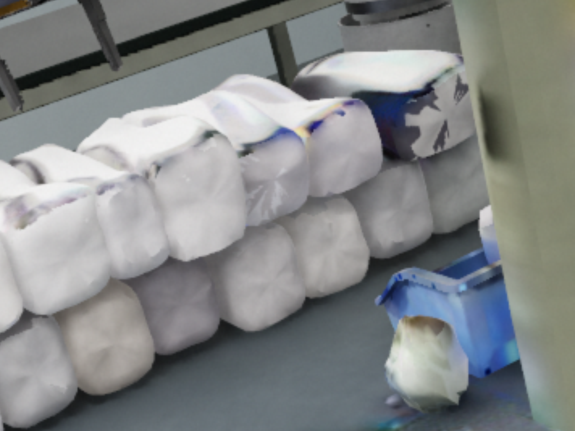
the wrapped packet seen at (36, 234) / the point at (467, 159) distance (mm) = 357
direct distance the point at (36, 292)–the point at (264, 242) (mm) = 174
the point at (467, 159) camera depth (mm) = 1103
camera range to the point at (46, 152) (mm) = 1103
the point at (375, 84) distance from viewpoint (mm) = 1103
